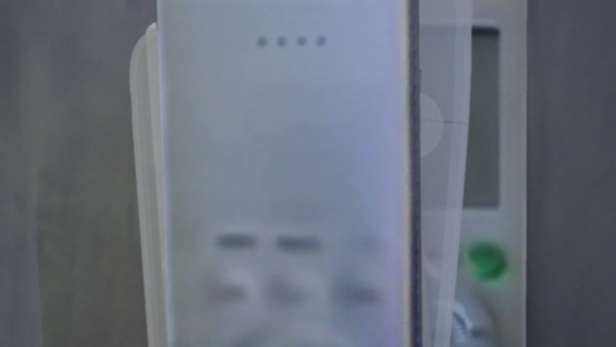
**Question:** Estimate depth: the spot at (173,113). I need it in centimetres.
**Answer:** 9.8 centimetres

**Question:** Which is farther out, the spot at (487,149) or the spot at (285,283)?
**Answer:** the spot at (487,149)

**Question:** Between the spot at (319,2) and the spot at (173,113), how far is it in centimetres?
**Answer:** 3.5 centimetres

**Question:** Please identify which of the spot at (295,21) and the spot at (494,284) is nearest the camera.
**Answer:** the spot at (295,21)

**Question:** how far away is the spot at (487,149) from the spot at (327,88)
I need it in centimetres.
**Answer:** 6.8 centimetres

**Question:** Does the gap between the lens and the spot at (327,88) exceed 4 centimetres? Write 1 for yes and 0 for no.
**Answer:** 1

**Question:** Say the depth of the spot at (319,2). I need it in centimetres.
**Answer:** 9.8 centimetres

